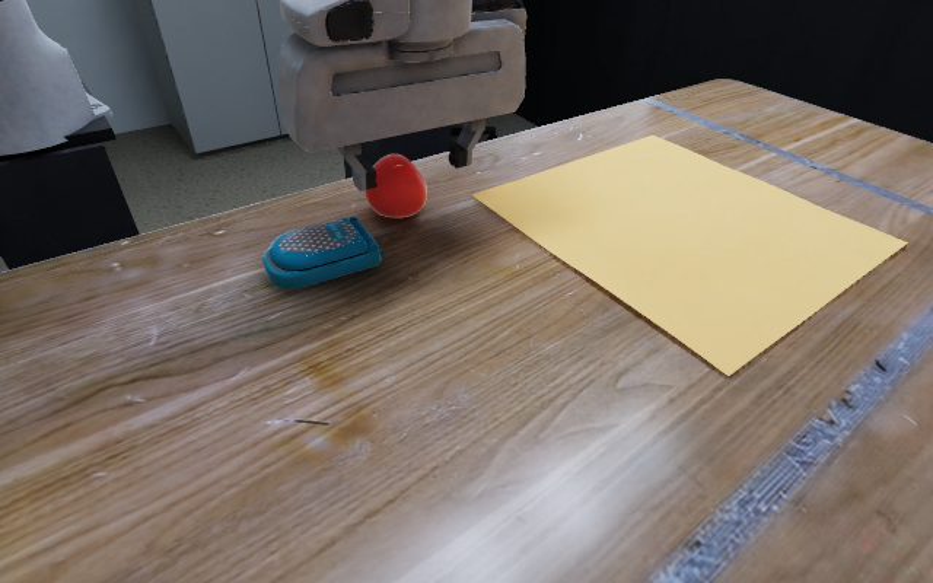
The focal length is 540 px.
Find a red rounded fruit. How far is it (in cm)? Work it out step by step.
Position in the image: (400, 196)
Endpoints: (395, 154), (395, 217)
Apparent size = 217 - 154 = 63 px
Actual size ≈ 5.7 cm
Distance = focal length × actual size / apparent size = 540 × 5.7 / 63 = 48.9 cm
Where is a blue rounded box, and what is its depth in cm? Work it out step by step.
Position in the image: (331, 257)
Endpoints: (264, 268), (371, 237)
Apparent size = √((371 - 264)² + (268 - 237)²) = 111 px
Actual size ≈ 8.9 cm
Distance = focal length × actual size / apparent size = 540 × 8.9 / 111 = 43.3 cm
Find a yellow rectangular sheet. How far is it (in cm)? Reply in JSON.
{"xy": [688, 219], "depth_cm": 54.0}
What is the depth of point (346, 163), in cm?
98.8
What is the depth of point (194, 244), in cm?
47.6
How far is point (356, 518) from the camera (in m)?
0.287
